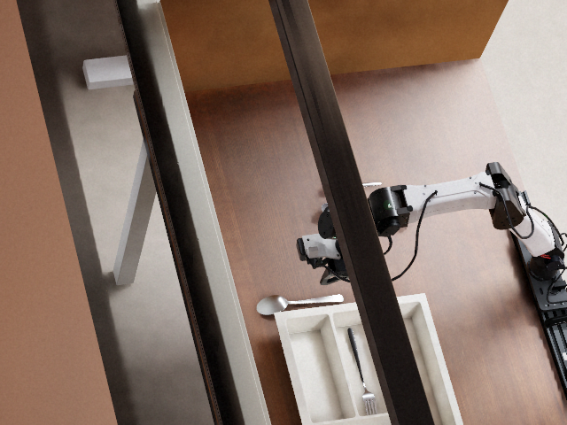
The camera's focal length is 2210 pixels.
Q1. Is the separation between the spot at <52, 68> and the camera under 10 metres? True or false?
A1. true

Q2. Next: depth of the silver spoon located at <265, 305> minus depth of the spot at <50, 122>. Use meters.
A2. -1.02

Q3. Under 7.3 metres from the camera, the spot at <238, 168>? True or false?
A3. true

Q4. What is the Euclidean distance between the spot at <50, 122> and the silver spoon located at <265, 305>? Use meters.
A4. 1.24

